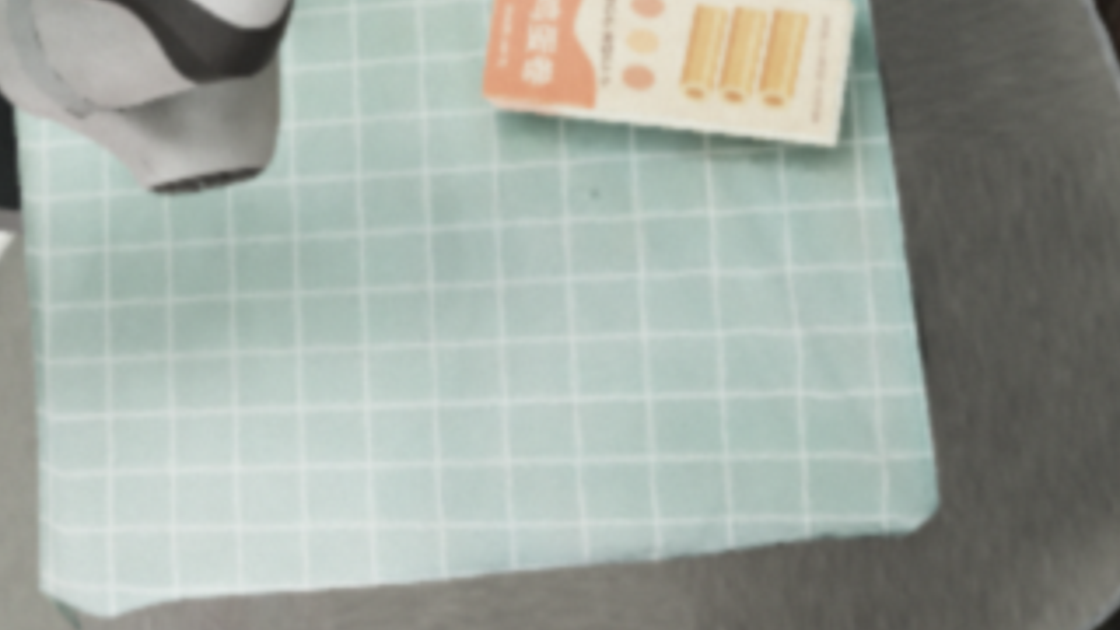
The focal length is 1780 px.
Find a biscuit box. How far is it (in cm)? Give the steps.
Pixel: (589, 47)
Edge pixels: (490, 32), (846, 72)
Size in the image = √((846 − 490)² + (72 − 32)²) = 358 px
Physical size ≈ 22.0 cm
Distance = focal length × physical size ÷ size in the image = 1780 × 22.0 ÷ 358 = 109.4 cm
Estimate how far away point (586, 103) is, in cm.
110.1
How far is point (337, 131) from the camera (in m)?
1.203
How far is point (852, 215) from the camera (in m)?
1.103
